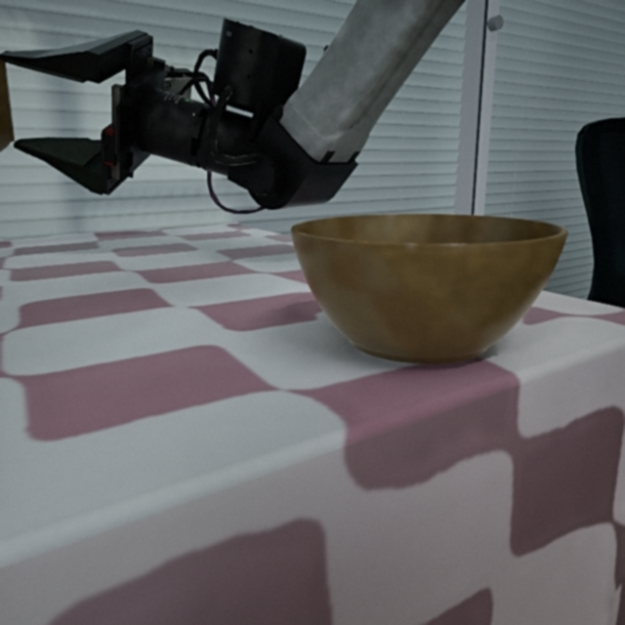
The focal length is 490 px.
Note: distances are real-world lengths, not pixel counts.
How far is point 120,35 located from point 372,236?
1.057 ft

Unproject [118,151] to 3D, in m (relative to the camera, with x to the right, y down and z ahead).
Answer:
(-0.166, -0.137, 0.422)

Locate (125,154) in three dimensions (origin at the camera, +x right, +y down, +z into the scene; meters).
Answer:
(-0.165, -0.139, 0.436)

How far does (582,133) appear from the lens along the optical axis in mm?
1100

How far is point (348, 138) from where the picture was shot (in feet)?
1.248

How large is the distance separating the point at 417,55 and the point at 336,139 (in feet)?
0.260

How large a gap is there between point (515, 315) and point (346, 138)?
9.20 inches

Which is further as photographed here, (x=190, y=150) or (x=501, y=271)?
(x=190, y=150)

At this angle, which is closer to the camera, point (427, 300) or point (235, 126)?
point (427, 300)

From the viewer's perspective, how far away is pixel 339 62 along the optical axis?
0.355 meters

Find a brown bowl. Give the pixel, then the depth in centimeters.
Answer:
(395, 275), 17.6 centimeters

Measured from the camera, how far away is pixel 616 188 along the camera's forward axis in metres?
1.039

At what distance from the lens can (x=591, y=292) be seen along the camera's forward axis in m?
0.971

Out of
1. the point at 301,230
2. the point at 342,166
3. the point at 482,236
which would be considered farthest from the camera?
the point at 342,166

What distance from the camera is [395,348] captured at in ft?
0.660

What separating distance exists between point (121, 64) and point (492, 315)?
39.0 cm

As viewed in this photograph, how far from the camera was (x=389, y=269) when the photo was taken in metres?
0.176

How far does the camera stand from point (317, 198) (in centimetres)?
42.8
